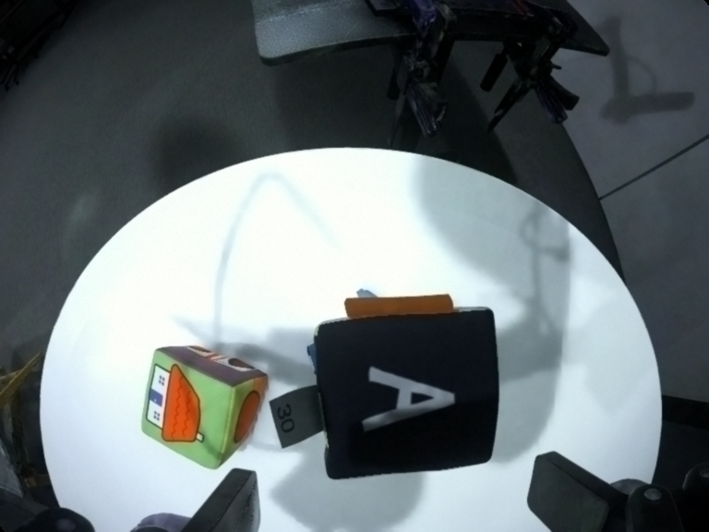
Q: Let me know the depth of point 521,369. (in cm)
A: 27 cm
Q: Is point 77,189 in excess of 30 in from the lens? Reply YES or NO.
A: YES
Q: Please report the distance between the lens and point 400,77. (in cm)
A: 35 cm
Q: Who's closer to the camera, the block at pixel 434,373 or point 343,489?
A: the block at pixel 434,373
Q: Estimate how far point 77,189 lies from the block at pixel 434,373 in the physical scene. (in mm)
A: 1859 mm
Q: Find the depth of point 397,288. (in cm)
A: 28 cm
